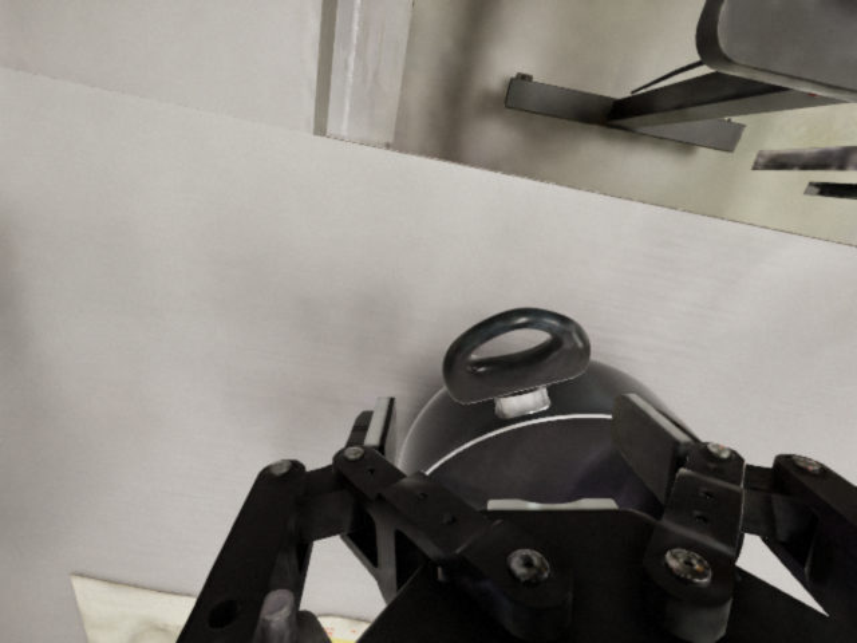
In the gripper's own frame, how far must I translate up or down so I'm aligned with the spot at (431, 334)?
Down 1.6 cm
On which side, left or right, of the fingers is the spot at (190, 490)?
Left
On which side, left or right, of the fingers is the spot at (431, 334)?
Left
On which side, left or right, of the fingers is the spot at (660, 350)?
Right
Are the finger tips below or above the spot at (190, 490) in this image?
Above
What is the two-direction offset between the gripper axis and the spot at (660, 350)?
Right 16.2 cm, down 3.0 cm
